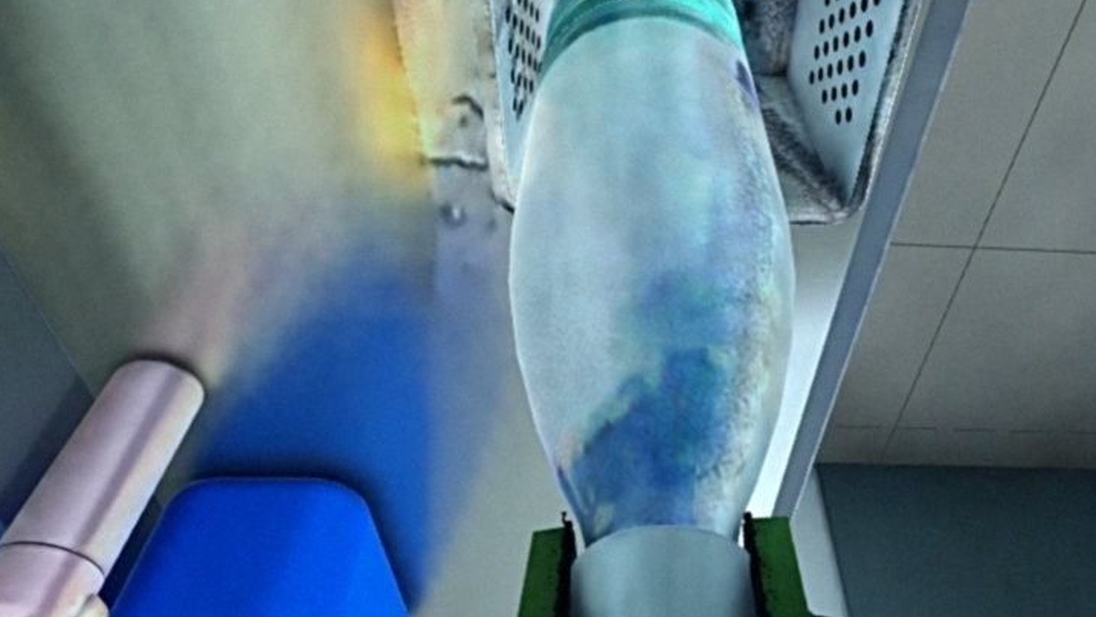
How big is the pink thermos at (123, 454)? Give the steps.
Actual span ≈ 14.4 cm
Endpoints: (60, 548), (183, 368)
Span in the image = √((183 − 60)² + (548 − 368)²) = 218 px
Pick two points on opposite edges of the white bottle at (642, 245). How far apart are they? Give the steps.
Actual span ≈ 6.9 cm
Endpoints: (510, 251), (790, 240)
Span in the image = √((790 − 510)² + (251 − 240)²) = 280 px
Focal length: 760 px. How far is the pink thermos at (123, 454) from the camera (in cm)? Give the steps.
Distance = focal length × actual span / span in the image = 760 × 14.4 / 218 = 50.2 cm
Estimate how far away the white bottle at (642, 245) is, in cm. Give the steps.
Distance = focal length × actual span / span in the image = 760 × 6.9 / 280 = 18.7 cm
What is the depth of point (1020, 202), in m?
1.58
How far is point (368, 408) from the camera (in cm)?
60.1
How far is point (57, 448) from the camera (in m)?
0.54
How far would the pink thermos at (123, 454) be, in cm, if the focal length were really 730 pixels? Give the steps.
Distance = focal length × actual span / span in the image = 730 × 14.4 / 218 = 48.2 cm
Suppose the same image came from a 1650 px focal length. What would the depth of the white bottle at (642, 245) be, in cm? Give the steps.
Distance = focal length × actual span / span in the image = 1650 × 6.9 / 280 = 40.7 cm
